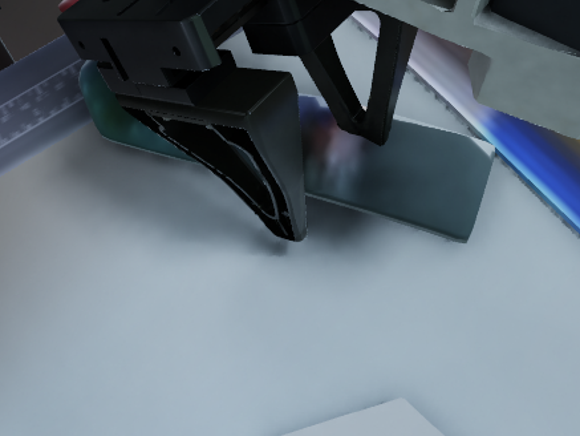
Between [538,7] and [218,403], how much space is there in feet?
0.511

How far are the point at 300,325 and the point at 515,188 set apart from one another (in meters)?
0.099

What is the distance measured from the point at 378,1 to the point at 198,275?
134mm

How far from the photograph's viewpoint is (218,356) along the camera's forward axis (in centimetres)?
22.1

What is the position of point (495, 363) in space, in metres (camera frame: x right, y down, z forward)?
(0.070, 0.050, 0.213)

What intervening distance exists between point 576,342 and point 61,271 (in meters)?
0.196

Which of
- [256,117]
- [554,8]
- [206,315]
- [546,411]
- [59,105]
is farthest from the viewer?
[59,105]

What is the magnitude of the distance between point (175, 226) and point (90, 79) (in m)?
0.091

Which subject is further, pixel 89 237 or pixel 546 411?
pixel 89 237

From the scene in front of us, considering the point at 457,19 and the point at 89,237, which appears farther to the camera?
the point at 89,237

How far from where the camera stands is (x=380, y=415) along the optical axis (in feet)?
0.657

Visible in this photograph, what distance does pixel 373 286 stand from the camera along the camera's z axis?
0.755 ft

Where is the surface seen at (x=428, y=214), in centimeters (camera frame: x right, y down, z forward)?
(5.1, -0.1, 23.3)

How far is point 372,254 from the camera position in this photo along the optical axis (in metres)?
0.237

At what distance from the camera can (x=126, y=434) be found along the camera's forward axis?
8.22 inches

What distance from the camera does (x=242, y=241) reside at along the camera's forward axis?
24.4 centimetres

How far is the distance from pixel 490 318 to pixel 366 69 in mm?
124

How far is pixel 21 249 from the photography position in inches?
9.88

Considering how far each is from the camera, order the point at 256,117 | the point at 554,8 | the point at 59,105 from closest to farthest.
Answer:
the point at 554,8, the point at 256,117, the point at 59,105

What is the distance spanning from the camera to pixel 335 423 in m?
0.200

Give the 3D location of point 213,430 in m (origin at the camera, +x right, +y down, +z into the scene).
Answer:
(-0.027, 0.075, 0.208)

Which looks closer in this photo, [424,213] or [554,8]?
[554,8]

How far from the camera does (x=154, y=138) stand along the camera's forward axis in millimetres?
265
